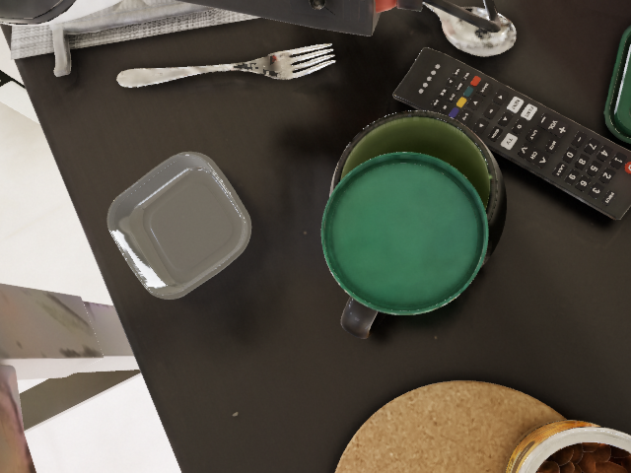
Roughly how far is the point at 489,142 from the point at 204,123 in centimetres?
21.2

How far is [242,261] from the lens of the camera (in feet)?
1.604

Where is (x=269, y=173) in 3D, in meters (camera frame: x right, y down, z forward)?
(-0.034, -0.046, 0.497)

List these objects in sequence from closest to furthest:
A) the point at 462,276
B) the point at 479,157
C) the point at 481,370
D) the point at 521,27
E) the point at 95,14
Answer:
the point at 462,276 < the point at 479,157 < the point at 481,370 < the point at 521,27 < the point at 95,14

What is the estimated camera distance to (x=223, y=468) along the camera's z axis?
18.32 inches

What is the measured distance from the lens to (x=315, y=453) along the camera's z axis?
45.6 cm

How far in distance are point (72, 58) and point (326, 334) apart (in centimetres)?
30.8

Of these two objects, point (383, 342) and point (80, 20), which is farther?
point (80, 20)

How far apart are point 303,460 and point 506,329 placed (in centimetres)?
16.2

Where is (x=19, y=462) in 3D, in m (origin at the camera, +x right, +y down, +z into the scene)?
(-0.271, 0.207, 0.605)

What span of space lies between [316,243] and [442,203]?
0.141m

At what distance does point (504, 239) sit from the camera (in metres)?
0.458

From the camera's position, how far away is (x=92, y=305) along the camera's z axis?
2.901 ft

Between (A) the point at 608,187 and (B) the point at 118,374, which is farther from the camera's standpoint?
(B) the point at 118,374

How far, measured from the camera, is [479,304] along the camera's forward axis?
17.85 inches

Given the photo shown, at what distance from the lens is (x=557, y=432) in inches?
14.77

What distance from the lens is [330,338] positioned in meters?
0.467
